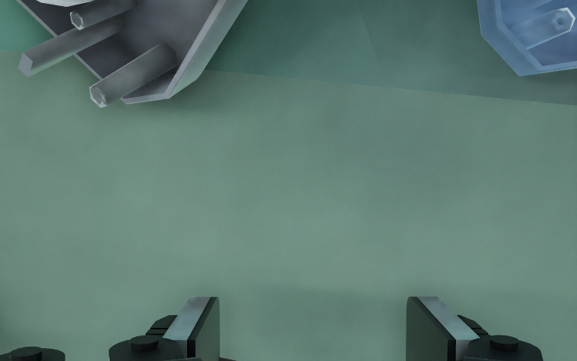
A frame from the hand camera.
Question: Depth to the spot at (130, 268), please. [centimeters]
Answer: 17.9 centimeters.

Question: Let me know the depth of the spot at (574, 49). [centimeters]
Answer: 16.7 centimeters.

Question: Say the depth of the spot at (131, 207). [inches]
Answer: 7.0 inches.

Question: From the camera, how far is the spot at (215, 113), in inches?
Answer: 6.9 inches.

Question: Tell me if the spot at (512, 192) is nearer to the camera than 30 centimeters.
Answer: Yes.

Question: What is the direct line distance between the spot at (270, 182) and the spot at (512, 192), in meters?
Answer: 0.072 meters.

